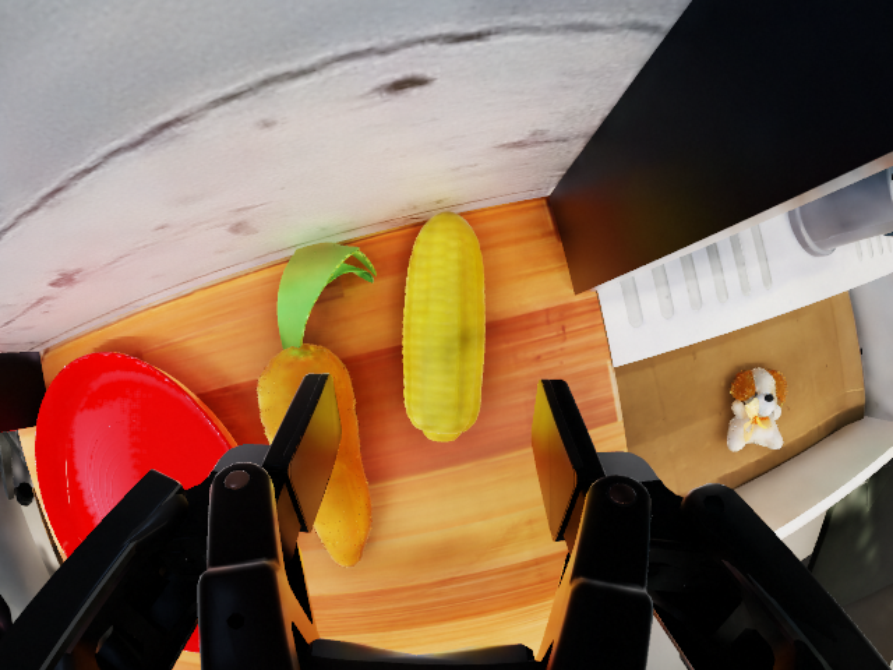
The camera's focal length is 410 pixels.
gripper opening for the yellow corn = 3.1 centimeters.
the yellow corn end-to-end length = 8.9 centimeters.
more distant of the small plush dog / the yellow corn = The small plush dog.
